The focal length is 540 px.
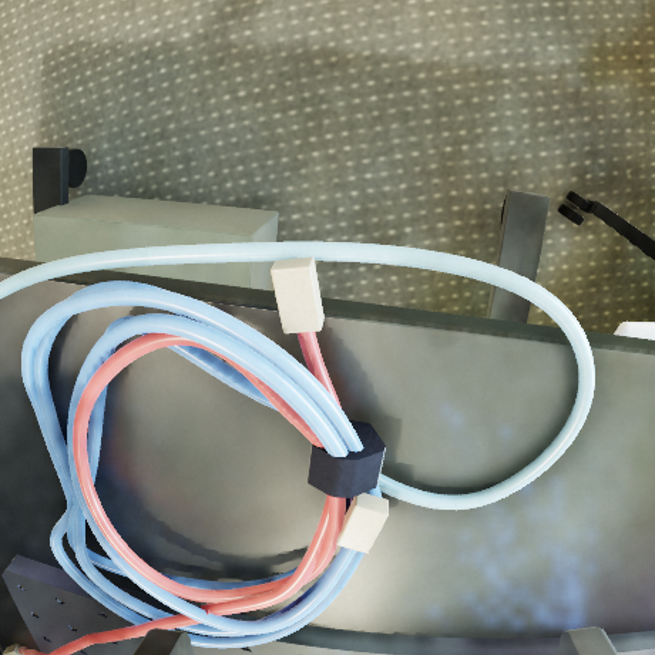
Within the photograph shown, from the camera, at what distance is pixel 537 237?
779 mm

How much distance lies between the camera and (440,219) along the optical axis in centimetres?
88.4

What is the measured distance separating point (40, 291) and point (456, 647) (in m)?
0.237

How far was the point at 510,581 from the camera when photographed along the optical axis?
0.210 m

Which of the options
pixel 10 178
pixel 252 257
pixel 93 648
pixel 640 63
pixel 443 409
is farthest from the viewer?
pixel 10 178

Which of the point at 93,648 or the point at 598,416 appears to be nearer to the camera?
the point at 598,416

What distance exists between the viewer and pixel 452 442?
183mm

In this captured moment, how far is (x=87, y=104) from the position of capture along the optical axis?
87.2cm

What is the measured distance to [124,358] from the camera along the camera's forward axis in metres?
0.164

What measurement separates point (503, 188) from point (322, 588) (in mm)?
793

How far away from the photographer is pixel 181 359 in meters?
0.183

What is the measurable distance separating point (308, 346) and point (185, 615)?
132 mm

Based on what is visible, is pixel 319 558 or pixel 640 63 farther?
pixel 640 63

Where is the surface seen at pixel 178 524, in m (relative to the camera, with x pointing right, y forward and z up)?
(-0.065, 0.216, -0.084)

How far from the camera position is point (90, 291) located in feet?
0.537

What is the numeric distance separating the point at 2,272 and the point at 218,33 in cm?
77.9

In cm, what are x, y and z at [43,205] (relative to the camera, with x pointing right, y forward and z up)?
(-50.2, 84.9, 20.6)

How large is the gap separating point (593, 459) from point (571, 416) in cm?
2.6

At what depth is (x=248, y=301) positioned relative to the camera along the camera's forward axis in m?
0.175

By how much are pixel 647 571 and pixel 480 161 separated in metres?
0.750

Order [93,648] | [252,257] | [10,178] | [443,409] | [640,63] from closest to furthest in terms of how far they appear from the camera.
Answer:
[252,257]
[443,409]
[93,648]
[640,63]
[10,178]

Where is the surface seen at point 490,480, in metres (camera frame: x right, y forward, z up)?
(0.059, 0.188, -0.057)

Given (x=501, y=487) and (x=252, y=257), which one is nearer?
(x=252, y=257)
